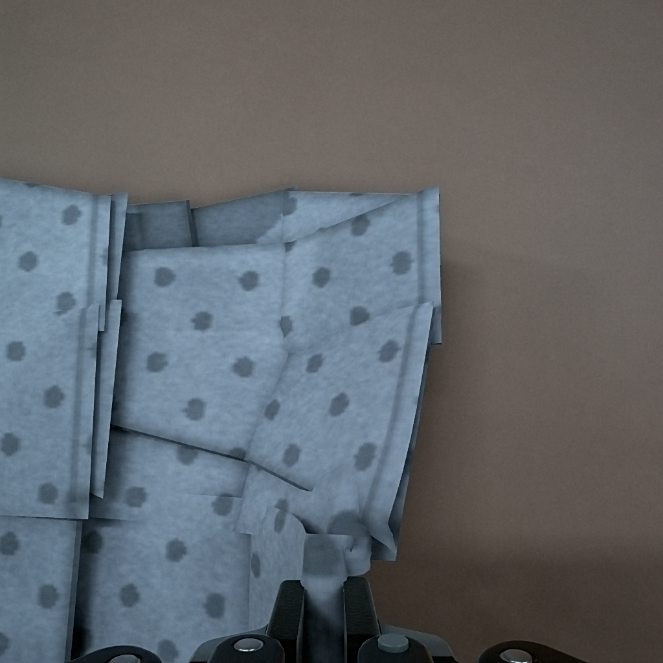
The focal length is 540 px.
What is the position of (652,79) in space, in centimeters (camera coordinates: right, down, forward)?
(15.2, -11.9, 25.5)

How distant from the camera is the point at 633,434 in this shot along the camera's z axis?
0.744ft

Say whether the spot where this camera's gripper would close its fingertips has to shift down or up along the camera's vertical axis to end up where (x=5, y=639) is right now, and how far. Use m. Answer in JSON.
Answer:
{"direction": "down", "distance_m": 0.045}

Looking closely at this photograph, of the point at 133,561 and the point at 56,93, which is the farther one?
the point at 56,93

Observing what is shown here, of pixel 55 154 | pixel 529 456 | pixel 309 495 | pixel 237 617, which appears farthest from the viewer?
pixel 55 154

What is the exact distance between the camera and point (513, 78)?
25.5 cm

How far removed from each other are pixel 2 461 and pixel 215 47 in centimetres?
20.6

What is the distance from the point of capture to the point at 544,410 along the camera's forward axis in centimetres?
22.9

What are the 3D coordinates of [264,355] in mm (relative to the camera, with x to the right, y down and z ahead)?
(-27, 10, 219)

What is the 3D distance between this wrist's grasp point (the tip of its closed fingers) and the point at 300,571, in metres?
0.017

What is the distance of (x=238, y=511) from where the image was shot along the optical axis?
0.205 m

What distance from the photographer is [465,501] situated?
223 millimetres

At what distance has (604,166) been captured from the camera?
247 mm

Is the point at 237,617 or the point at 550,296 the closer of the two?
the point at 237,617

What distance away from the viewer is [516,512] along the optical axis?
0.728ft

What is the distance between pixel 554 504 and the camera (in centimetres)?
22.2

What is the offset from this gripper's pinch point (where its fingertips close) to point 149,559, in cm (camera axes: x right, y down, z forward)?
(-6.9, 1.8, 8.0)

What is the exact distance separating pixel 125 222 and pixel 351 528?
0.165 meters

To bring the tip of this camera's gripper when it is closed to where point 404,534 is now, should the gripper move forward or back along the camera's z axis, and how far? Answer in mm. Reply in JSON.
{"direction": "forward", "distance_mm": 91}

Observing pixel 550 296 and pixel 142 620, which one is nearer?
pixel 142 620

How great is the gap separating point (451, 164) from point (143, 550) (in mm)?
211

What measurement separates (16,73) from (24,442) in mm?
177

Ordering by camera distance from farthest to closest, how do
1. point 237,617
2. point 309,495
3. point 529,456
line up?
point 529,456 > point 237,617 > point 309,495

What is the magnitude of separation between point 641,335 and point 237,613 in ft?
0.660

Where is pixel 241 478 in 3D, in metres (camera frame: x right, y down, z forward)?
(-0.036, 0.059, 0.214)

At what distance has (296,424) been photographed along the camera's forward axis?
19.6cm

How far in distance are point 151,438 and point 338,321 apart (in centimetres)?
9.0
